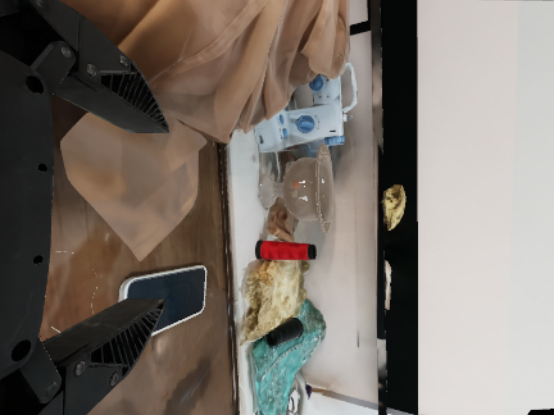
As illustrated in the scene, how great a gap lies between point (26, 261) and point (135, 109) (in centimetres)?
9.1

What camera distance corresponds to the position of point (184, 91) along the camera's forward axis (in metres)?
0.31

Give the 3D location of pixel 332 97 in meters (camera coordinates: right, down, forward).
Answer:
(0.115, -0.228, 0.511)

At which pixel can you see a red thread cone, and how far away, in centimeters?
[262, 249], 54.5 centimeters

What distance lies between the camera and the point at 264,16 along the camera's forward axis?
0.26 meters

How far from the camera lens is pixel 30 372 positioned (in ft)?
0.25

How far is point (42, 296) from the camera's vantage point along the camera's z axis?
0.07 meters

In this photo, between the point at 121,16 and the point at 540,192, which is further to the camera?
the point at 540,192

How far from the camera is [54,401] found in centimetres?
8.5

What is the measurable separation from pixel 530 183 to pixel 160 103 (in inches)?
31.57

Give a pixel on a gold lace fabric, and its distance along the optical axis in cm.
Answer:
(276, 293), 56.8 cm

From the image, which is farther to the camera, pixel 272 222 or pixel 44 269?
pixel 272 222

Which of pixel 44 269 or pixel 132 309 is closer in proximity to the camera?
pixel 44 269

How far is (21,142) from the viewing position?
0.06 m

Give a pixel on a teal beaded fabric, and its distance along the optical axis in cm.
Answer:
[272, 398], 54.9 cm

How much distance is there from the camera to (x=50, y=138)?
68mm

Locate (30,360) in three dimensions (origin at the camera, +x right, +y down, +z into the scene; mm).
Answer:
(-75, 46, 75)

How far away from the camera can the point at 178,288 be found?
0.38 m

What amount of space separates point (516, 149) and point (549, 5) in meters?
0.31

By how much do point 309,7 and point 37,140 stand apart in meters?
0.36

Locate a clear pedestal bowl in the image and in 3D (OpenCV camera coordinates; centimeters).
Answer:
(299,192), at (4.4, -3.1, 49.9)
